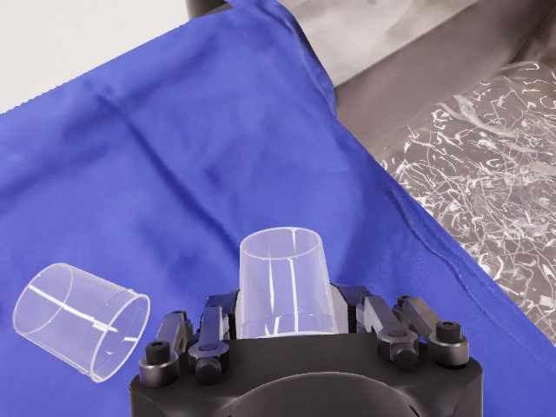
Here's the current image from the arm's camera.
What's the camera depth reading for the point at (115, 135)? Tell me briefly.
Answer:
About 311 millimetres from the camera.
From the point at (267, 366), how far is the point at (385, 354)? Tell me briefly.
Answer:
32 millimetres or so.
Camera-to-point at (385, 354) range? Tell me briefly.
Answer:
119 millimetres from the camera.
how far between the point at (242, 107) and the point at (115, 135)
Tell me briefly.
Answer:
94 millimetres
